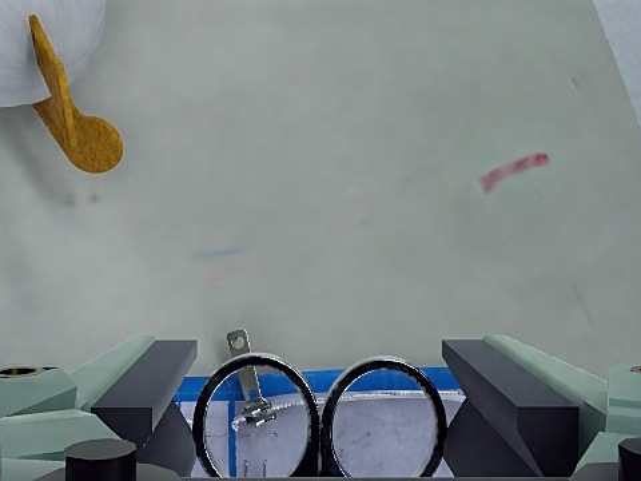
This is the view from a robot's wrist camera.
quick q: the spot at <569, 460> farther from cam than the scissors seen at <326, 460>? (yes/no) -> no
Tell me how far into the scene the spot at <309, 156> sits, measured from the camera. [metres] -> Depth: 0.235 m.
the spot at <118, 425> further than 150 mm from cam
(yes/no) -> no
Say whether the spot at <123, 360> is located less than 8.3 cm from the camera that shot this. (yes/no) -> no
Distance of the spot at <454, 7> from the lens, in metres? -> The camera is 0.235 m from the spot at <454, 7>.
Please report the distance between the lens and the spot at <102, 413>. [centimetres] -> It's roughly 9.8 cm from the lens.
